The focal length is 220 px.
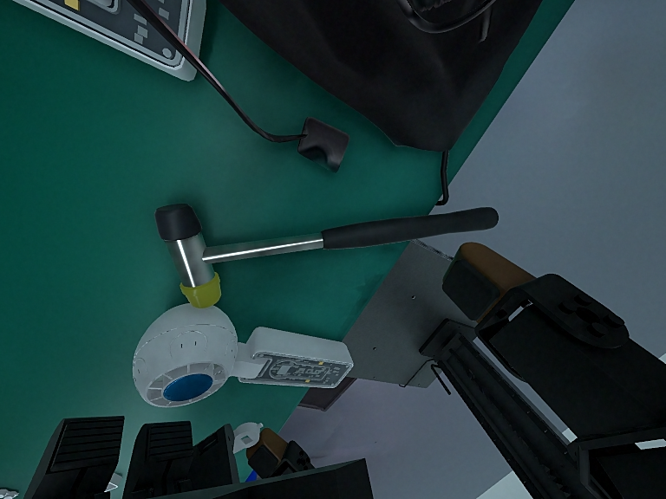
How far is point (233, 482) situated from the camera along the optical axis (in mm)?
136

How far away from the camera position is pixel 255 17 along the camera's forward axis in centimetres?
8.3

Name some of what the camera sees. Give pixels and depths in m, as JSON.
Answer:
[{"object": "white handheld fan", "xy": [195, 368], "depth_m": 0.138}]

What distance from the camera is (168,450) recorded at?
0.113 metres

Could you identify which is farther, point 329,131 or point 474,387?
point 474,387

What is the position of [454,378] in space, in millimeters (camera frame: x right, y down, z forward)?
(398, 421, 721)

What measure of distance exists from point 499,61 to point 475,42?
0.092 ft

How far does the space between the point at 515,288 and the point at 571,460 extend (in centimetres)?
71.4

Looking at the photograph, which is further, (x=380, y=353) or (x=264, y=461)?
(x=380, y=353)

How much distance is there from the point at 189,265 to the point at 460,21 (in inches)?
7.36

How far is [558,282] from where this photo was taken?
0.264ft

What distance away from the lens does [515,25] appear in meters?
0.123

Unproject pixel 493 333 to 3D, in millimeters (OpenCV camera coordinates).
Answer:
(74, 38, 101)

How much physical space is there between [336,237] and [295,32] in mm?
108

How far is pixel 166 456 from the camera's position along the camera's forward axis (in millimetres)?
111

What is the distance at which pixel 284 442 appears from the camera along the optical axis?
213 mm

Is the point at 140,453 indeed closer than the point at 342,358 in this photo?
Yes

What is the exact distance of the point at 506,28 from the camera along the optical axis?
12.1cm
